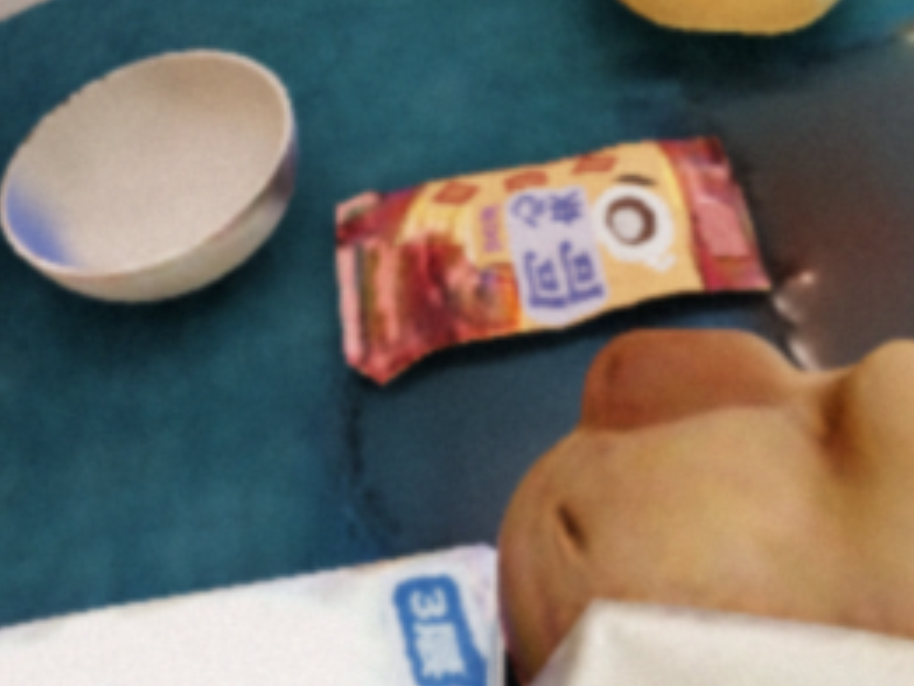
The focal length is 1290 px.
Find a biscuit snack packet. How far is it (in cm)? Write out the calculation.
Position in the image: (670, 197)
Edge pixels: (339, 295), (741, 199)
Apparent size = √((741 − 339)² + (295 − 199)²) = 413 px
Actual size ≈ 16.0 cm
Distance = focal length × actual size / apparent size = 1290 × 16.0 / 413 = 50.0 cm
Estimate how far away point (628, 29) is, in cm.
58.7
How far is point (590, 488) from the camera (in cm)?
33.6
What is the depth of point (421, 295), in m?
0.486
